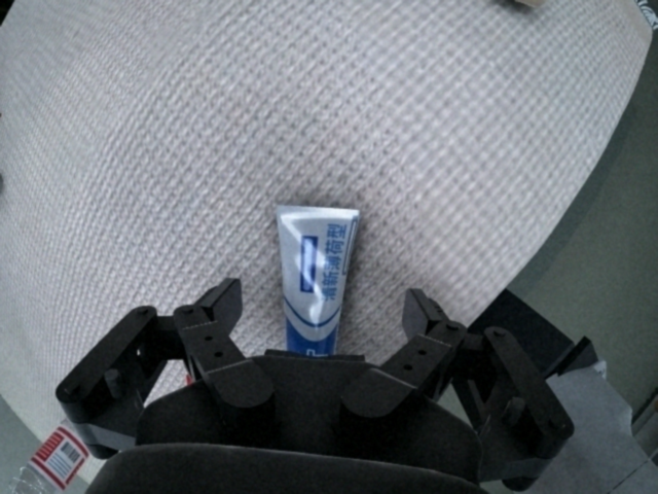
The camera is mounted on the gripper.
Prompt: How far is point (514, 247) from the toothpaste tube at (308, 245)? [cm]
Response: Somewhere around 15.1 centimeters.

Prompt: How far is point (432, 347) from point (336, 111)? [cm]
Response: Somewhere around 14.6 centimeters.

Prompt: How far is point (221, 111) from point (632, 237)? [cm]
Response: Somewhere around 178.7 centimeters.

